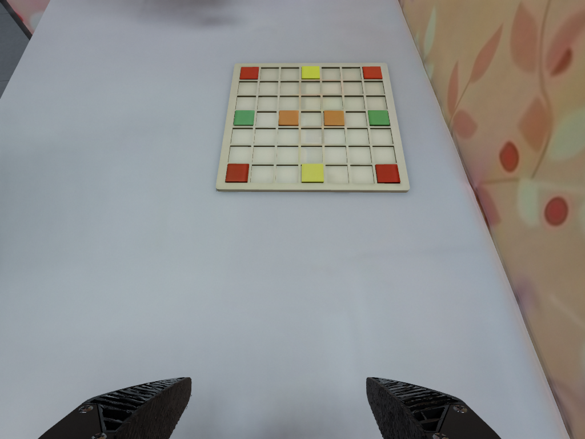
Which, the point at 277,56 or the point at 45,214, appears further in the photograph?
the point at 277,56

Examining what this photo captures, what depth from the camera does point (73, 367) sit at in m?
0.285

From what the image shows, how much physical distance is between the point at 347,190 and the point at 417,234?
0.088m

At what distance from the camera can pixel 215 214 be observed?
35.5 centimetres

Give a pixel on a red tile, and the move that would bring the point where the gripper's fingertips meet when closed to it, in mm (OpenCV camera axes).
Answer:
(381, 171), offset (111, -147, 179)

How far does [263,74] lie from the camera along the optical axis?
1.508ft

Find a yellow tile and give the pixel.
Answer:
[316, 174]

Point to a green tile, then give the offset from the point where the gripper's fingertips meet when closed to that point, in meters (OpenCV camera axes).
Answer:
(245,115), offset (-0.053, -0.227, 0.225)

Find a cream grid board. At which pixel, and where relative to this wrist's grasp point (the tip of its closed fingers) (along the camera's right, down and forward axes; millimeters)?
[323, 144], offset (45, -183, 201)

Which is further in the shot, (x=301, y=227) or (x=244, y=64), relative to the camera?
(x=244, y=64)

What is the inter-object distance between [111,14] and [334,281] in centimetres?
57.7

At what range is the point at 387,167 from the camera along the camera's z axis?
1.227 feet

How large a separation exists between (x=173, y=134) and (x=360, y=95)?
25.2 centimetres

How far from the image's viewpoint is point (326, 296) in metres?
0.310

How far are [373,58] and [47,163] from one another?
46.1 centimetres

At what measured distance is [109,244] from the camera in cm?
34.0

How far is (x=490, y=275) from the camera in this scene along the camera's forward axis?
1.043 ft

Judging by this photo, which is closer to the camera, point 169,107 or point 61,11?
point 169,107

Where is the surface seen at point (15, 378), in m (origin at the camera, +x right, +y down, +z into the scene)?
(-0.243, 0.139, 0.281)

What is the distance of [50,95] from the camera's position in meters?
0.449

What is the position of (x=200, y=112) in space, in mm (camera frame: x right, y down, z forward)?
(-123, -142, 429)
